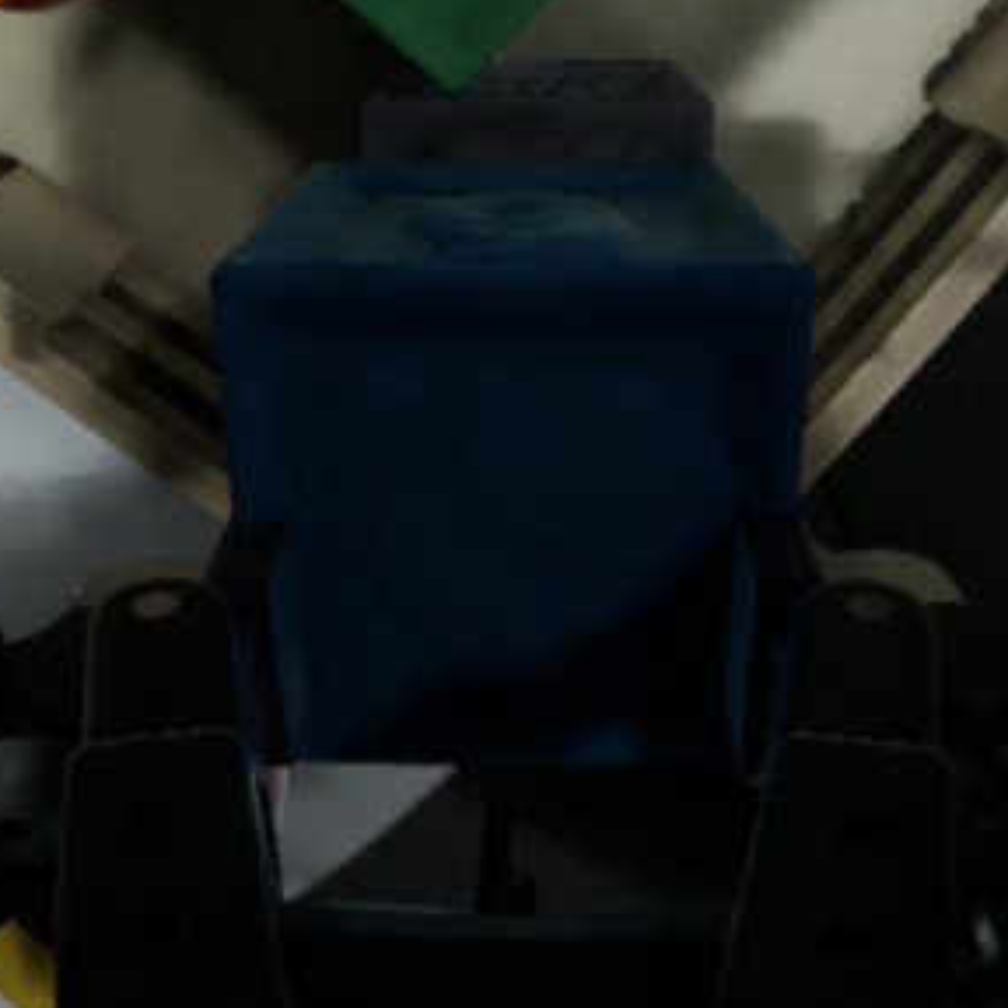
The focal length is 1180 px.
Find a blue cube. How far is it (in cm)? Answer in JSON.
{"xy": [498, 558], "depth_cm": 11.1}
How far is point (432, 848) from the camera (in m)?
1.257
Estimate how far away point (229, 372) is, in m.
0.103
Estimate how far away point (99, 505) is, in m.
0.266
